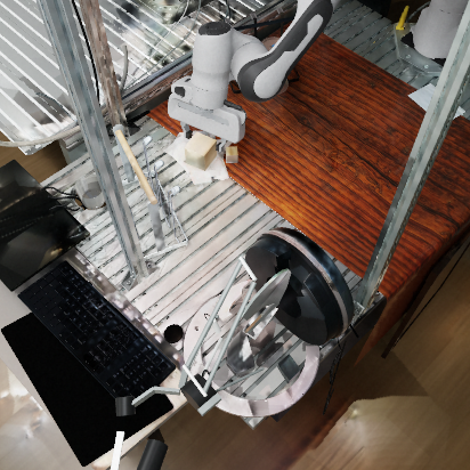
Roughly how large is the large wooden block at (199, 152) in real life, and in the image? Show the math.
Actual span ≈ 8.3 cm
Edge pixels: (194, 166), (207, 135)
Span in pixels = √((207 − 194)² + (166 − 135)²) = 34 px
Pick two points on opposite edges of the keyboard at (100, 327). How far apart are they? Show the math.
Actual span ≈ 13.3 cm
Edge pixels: (73, 355), (118, 310)
Span in pixels = √((118 − 73)² + (355 − 310)²) = 64 px
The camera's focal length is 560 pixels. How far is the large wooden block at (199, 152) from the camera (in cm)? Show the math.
Depth = focal length × actual span ÷ span in pixels = 560 × 8.3 ÷ 34 = 136.7 cm
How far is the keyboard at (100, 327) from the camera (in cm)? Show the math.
Depth = focal length × actual span ÷ span in pixels = 560 × 13.3 ÷ 64 = 116.4 cm
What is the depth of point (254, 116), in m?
1.54
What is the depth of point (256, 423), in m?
1.11
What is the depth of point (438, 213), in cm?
138.4
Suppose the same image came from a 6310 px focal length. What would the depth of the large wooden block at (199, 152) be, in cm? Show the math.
Depth = focal length × actual span ÷ span in pixels = 6310 × 8.3 ÷ 34 = 1540.4 cm
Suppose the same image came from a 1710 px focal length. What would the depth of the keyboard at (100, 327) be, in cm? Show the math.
Depth = focal length × actual span ÷ span in pixels = 1710 × 13.3 ÷ 64 = 355.4 cm
